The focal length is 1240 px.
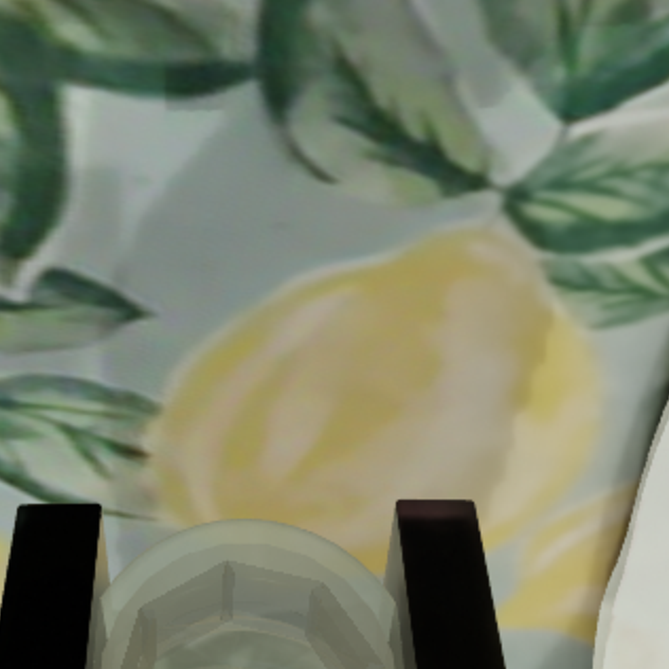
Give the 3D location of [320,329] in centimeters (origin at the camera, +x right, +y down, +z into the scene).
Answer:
(-0.2, -0.1, 17.9)

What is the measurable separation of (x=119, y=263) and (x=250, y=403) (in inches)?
1.42

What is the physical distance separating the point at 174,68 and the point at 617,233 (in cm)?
6.5

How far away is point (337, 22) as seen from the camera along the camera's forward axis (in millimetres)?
138

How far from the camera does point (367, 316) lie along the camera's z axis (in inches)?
6.99

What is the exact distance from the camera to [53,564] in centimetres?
10.3

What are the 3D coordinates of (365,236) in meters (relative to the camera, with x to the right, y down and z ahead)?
(0.004, -0.013, 0.165)

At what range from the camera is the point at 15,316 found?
0.173 m

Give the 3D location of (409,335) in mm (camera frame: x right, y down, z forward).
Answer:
(11, 0, 181)

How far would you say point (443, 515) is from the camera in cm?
10.8

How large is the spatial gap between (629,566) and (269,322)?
8.3 cm

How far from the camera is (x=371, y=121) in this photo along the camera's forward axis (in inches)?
5.91

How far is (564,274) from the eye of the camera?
0.174 meters

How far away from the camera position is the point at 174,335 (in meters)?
0.178

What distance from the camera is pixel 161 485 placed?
207mm
